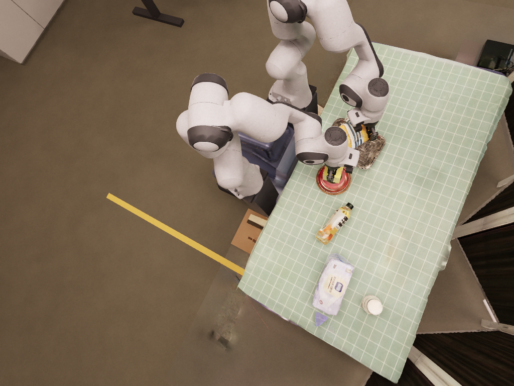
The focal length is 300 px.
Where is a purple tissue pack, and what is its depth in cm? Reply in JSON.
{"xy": [332, 282], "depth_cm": 117.4}
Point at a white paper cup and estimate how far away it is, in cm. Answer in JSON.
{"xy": [369, 302], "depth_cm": 113.1}
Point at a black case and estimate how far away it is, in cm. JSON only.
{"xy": [489, 57], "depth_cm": 204.4}
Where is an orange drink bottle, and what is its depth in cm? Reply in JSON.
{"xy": [336, 224], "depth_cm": 126.6}
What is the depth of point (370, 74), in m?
1.066
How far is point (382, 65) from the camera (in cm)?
107.2
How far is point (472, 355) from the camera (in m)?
1.139
